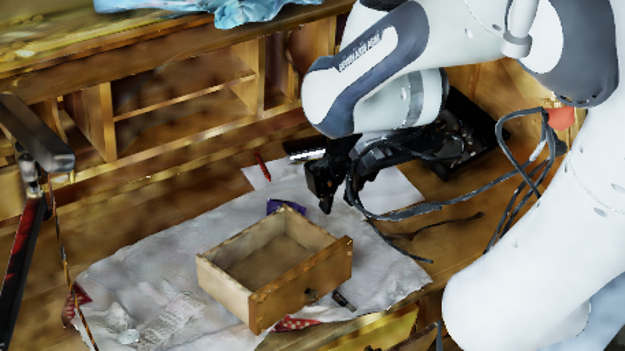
- sensor-to-wooden drawer seen at column 298, row 260 distance: 5 ft.
- Euclidean the spot at column 174, row 269–the spot at column 493, row 152: 2 ft.
- distance the spot at column 561, row 288 to the wooden drawer seen at column 298, row 260: 2 ft.
- the spot at column 134, row 215 to the spot at column 488, row 175 dist: 2 ft.
- distant one of the spot at column 134, row 215, the spot at column 561, row 288: The spot at column 134, row 215.
- camera range to the spot at column 488, row 175: 6 ft.
